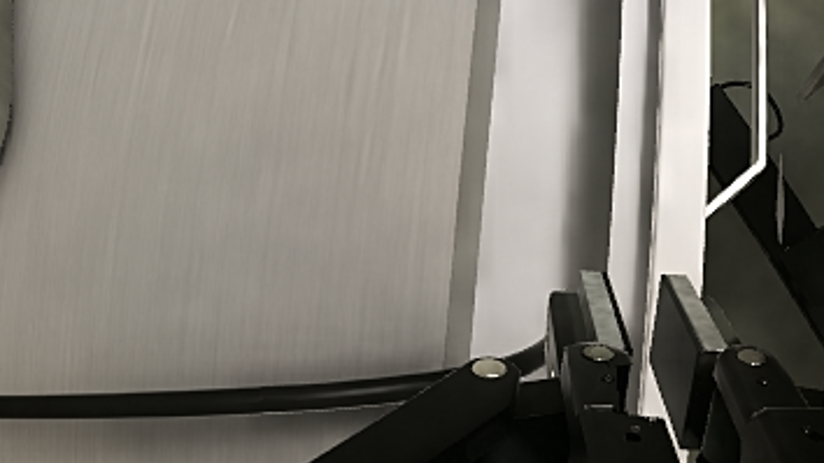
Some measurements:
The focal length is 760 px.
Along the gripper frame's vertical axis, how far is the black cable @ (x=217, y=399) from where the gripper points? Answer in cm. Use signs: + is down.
4.1
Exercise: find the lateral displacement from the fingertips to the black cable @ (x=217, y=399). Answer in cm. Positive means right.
-11.1
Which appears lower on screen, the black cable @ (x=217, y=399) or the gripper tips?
the black cable @ (x=217, y=399)
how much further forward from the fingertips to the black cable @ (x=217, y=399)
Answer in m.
0.027
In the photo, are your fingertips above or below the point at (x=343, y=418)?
above
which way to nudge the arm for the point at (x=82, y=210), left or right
left
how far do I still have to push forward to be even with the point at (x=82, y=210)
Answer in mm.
96
